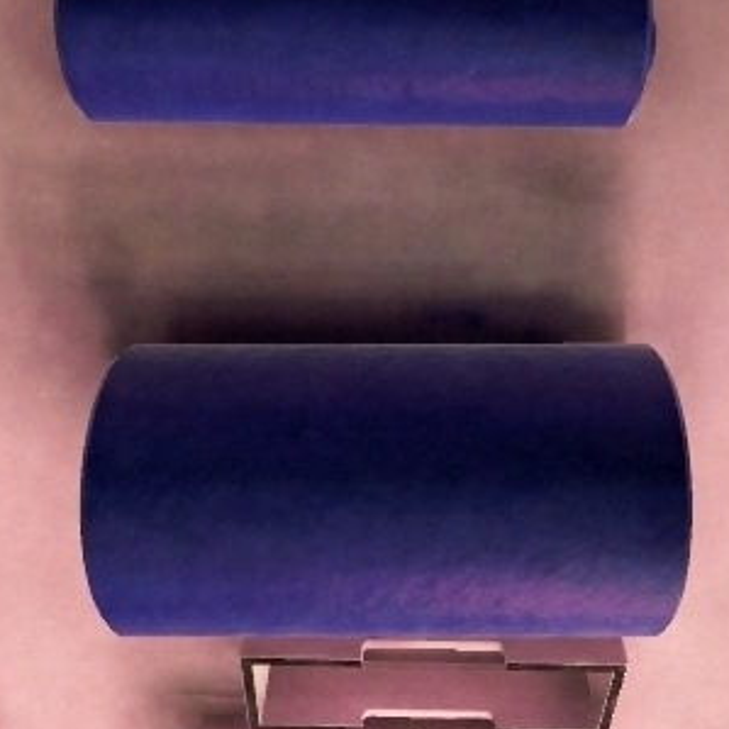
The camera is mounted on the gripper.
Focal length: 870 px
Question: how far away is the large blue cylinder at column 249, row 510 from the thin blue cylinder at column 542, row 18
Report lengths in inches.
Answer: I get 2.0 in.

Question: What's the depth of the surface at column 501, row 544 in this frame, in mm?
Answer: 81 mm or so.

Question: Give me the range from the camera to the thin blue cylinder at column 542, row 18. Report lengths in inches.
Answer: It's 2.8 in away.

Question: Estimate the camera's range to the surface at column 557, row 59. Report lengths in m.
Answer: Around 0.071 m.

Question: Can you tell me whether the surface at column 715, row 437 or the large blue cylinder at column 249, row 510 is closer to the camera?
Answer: The large blue cylinder at column 249, row 510.

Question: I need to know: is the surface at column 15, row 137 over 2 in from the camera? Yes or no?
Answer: yes

